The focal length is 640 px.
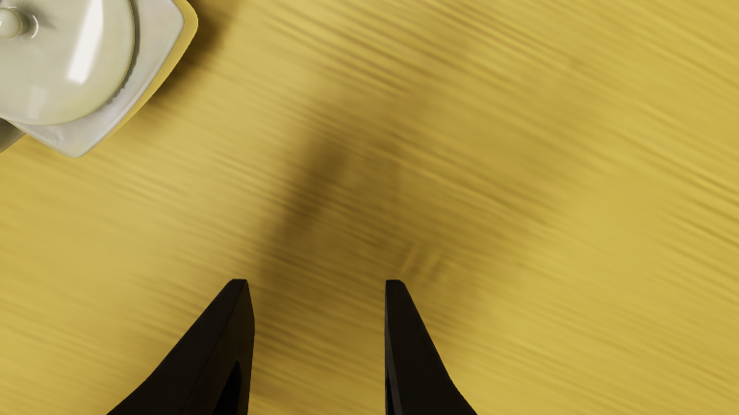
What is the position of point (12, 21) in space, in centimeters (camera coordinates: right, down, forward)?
(-9.0, -4.7, 16.1)

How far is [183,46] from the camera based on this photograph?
203mm

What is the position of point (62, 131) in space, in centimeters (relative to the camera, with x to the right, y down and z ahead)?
(-9.1, -2.3, 18.9)

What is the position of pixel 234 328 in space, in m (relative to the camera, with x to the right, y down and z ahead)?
(-0.023, 0.020, 0.108)

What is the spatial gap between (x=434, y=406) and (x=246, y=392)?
1.91 inches

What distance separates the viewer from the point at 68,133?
18.9 cm

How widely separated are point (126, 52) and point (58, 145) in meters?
0.039

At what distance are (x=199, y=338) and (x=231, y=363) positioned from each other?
0.40 inches

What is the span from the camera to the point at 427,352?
95 millimetres

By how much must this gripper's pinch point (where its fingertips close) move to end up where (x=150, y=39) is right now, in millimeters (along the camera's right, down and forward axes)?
(-53, -66, 58)

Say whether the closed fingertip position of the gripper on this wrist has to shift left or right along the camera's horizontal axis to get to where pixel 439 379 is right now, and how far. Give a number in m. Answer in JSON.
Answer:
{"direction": "right", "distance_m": 0.020}

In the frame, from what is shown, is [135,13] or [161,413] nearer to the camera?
[161,413]

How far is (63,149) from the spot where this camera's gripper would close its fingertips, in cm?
11.3

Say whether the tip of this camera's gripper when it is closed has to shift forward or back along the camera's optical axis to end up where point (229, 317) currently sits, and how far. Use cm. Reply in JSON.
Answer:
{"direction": "back", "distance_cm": 1.9}

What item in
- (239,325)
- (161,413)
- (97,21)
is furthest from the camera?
(97,21)

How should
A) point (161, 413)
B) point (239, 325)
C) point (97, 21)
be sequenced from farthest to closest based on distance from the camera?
point (97, 21) > point (239, 325) > point (161, 413)

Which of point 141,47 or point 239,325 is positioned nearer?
point 239,325

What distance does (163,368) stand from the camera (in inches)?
3.57

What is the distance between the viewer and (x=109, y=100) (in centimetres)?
18.6

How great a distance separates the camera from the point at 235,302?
10.9cm

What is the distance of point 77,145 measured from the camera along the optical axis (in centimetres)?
19.2

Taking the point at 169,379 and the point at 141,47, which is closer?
the point at 169,379

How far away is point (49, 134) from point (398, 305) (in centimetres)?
13.5

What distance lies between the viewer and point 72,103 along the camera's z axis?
0.179 m

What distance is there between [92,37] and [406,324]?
12.6 centimetres

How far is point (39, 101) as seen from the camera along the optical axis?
0.178 metres
